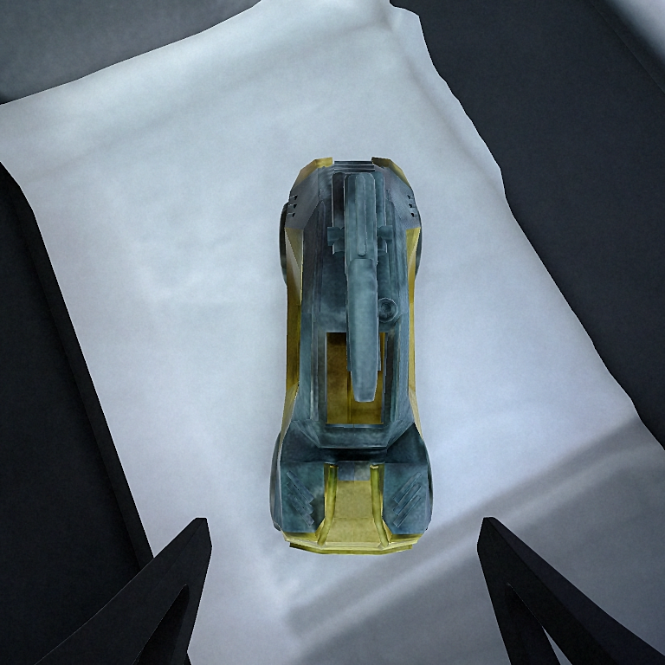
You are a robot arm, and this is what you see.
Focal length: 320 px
Prompt: In terms of distance to the camera, which is greater: the spot at column 461, row 184 or the blue grey toy gun at pixel column 352, row 214?
Response: the spot at column 461, row 184

Prompt: In terms of distance to the camera, which is greater: the spot at column 568, row 164 or the spot at column 344, row 319?
Response: the spot at column 568, row 164

Prompt: In terms of distance to the camera, which is greater: the spot at column 155, row 527 or the spot at column 569, row 88?
Response: the spot at column 155, row 527

Prompt: depth of the spot at column 584, row 226
Response: about 5.9 in

Prompt: From where this photo was taken, how far away is the spot at column 622, row 274?
Response: about 5.6 in

